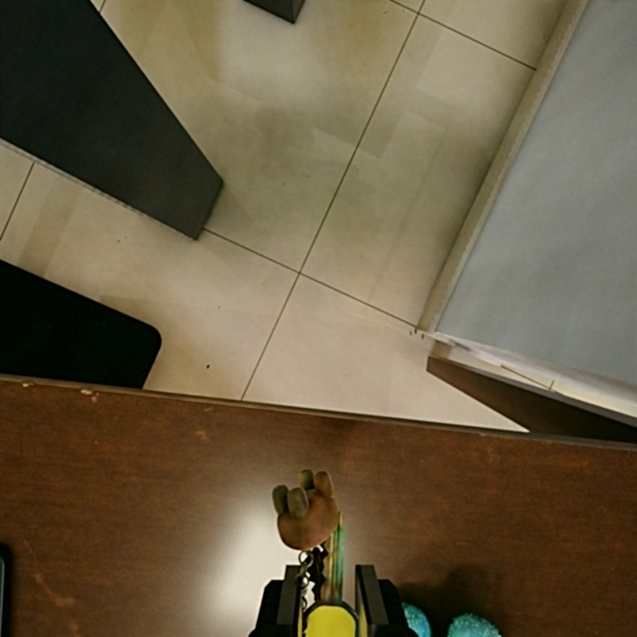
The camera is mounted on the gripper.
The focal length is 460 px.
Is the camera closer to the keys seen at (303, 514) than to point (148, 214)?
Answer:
yes
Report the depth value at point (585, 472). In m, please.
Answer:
0.27 meters
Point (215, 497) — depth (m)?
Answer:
0.27 meters
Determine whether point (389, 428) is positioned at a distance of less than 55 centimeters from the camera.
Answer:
yes
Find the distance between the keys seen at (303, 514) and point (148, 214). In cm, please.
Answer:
64 centimeters
